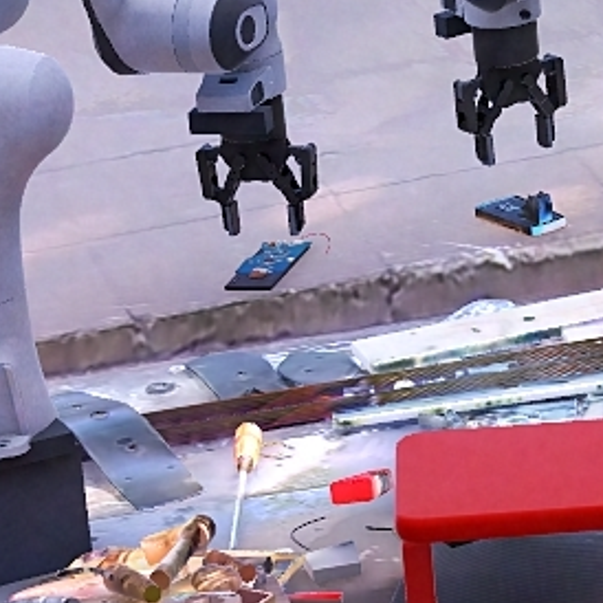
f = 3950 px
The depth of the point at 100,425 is 4.2 m.
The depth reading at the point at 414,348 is 4.4 m.
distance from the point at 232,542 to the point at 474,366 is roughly 0.5 m
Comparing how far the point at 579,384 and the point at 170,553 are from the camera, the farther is the point at 579,384.
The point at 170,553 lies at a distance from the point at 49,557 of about 0.3 m.
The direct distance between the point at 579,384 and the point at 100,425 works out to 0.5 m.
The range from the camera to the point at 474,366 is 4.3 m.
